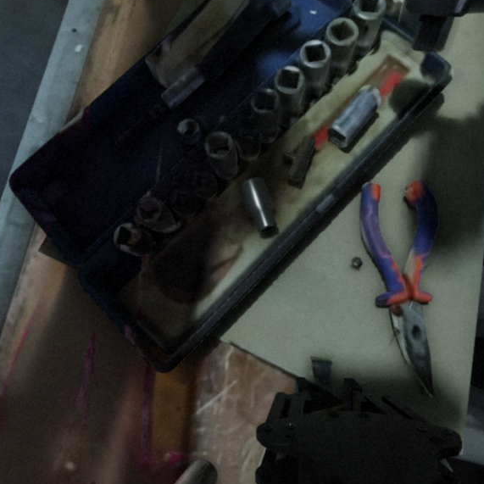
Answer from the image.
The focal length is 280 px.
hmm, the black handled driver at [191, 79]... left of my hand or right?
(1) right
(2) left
2
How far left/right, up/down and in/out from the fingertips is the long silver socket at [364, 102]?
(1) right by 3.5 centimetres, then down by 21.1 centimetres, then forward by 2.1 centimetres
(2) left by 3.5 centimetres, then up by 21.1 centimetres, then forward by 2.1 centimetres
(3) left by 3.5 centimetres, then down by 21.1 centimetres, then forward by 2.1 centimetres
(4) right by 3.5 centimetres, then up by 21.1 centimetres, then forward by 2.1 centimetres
4
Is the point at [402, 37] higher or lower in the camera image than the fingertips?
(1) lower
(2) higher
2
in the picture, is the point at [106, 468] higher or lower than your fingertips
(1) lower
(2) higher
1
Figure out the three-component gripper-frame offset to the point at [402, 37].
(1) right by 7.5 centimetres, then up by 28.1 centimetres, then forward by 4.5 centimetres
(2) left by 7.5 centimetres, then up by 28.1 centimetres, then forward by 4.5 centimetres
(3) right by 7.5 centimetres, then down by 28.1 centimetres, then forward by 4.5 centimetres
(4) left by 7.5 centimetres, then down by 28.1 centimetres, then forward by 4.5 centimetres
1
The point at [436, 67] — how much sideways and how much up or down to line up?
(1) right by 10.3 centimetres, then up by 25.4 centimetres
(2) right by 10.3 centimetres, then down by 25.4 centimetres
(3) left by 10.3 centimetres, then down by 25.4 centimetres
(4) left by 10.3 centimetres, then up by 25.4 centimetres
1
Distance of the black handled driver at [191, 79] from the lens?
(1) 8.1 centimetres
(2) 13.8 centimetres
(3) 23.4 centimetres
3
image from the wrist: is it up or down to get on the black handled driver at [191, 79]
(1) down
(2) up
2
